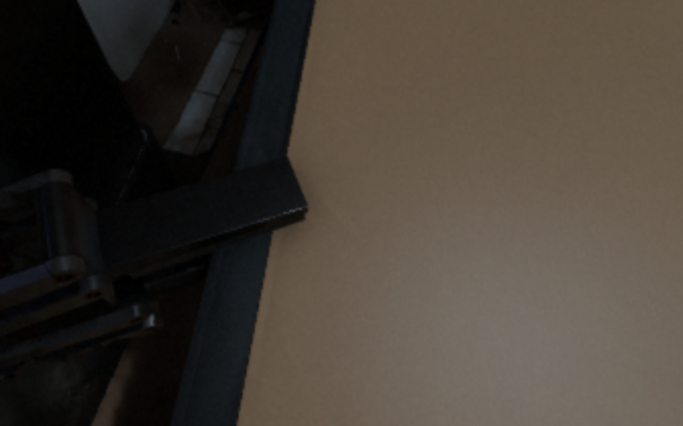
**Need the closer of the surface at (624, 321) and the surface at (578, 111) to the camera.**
surface at (624, 321)

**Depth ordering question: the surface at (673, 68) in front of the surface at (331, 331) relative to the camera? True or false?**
False

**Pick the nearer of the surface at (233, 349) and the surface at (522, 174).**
surface at (233, 349)

